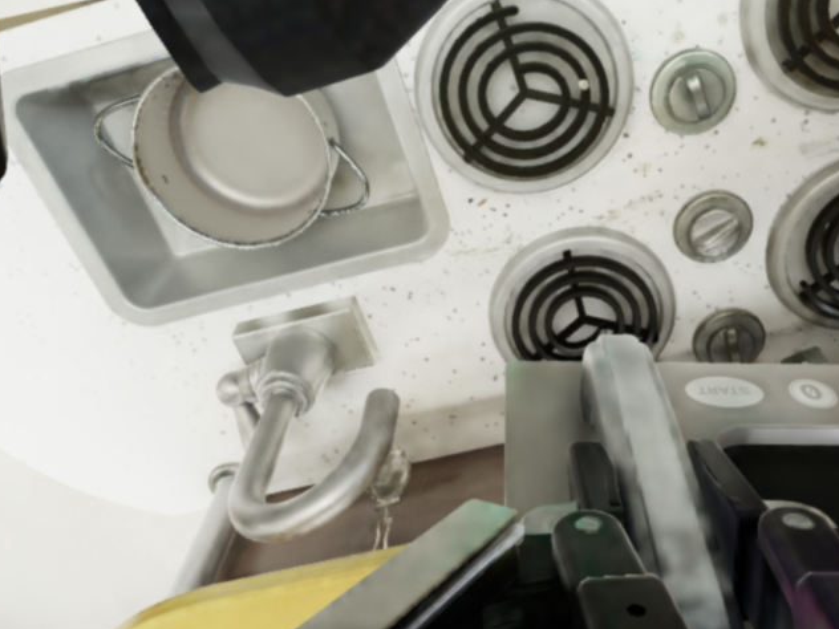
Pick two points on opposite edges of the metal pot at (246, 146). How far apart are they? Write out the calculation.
Real size ≈ 13.4 cm
Edge pixels: (150, 197), (328, 104)
Size in the image = sqrt((328 - 150)^2 + (197 - 104)^2) = 201 px
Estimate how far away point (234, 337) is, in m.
0.50
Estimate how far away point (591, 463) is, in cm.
14.8
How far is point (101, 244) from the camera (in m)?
0.49
